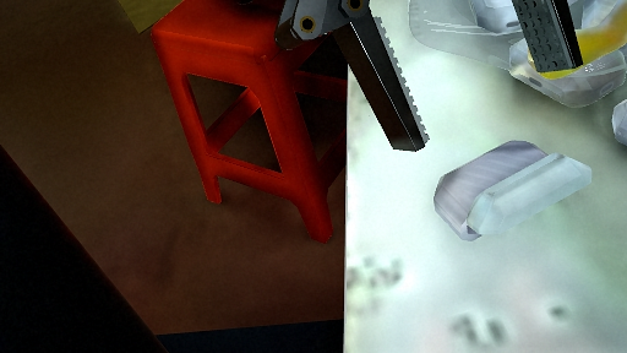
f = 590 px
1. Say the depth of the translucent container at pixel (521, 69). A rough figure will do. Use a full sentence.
The distance between the camera and the translucent container at pixel (521, 69) comes out to 0.3 m.
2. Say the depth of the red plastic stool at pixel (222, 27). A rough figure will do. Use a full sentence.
The distance between the camera and the red plastic stool at pixel (222, 27) comes out to 1.0 m.
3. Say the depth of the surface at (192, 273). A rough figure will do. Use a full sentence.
The distance between the camera and the surface at (192, 273) comes out to 1.3 m.
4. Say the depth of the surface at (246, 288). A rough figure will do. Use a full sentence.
The distance between the camera and the surface at (246, 288) comes out to 1.2 m.
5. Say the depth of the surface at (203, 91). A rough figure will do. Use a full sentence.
The distance between the camera and the surface at (203, 91) comes out to 1.7 m.
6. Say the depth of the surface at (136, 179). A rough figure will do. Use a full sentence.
The distance between the camera and the surface at (136, 179) comes out to 1.5 m.
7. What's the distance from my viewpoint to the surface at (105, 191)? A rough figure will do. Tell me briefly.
The depth of the surface at (105, 191) is 1.5 m.
